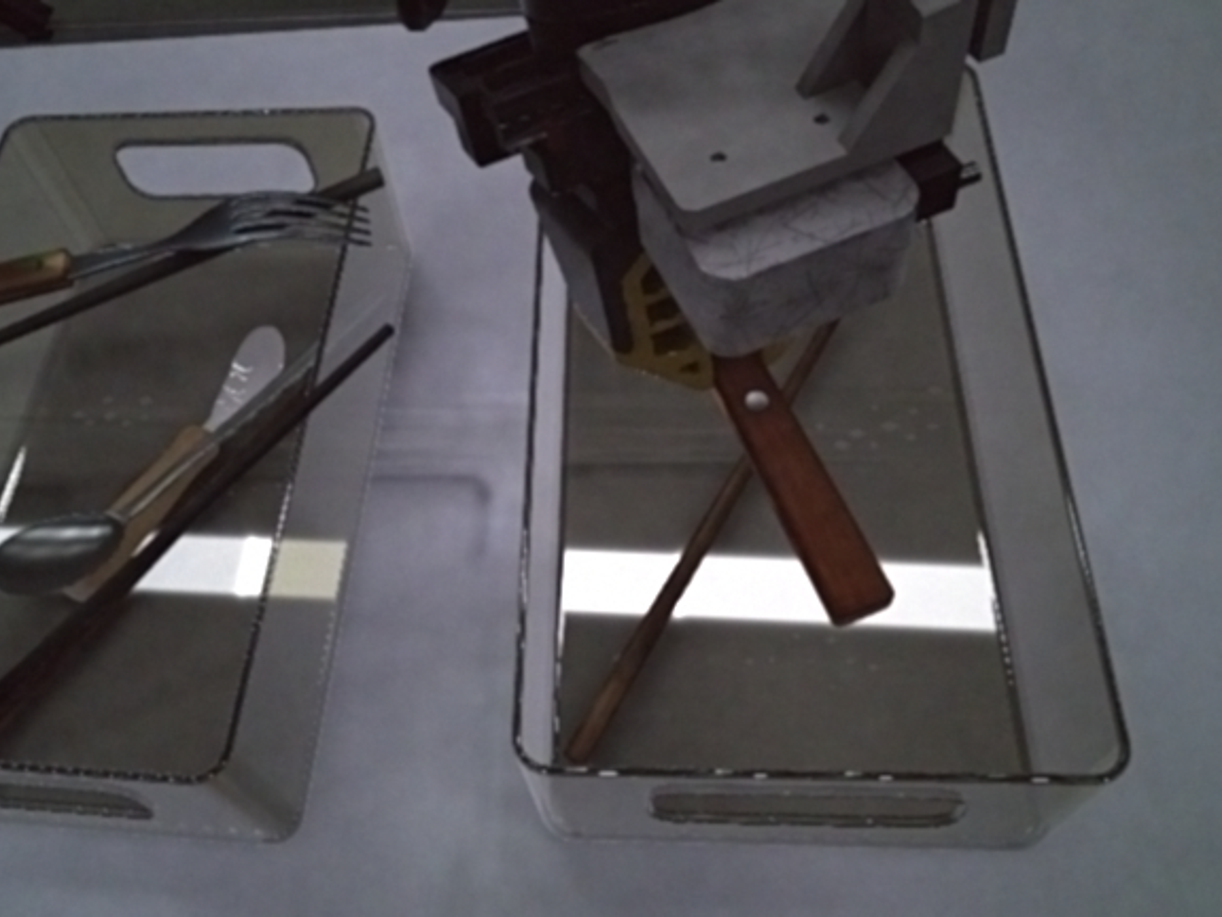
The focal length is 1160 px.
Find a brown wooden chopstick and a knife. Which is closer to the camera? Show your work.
Brown wooden chopstick: pixel (612, 701), depth ≈ 37.4 cm
Knife: pixel (849, 586), depth ≈ 28.1 cm
Compare the depths: 28.1 < 37.4
Closer: knife
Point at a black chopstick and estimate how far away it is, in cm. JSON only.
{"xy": [147, 557], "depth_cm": 37.2}
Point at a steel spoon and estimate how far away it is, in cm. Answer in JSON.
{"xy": [28, 572], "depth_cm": 40.5}
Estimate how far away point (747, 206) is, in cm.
20.3
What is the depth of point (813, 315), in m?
0.22
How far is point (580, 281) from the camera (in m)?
0.29
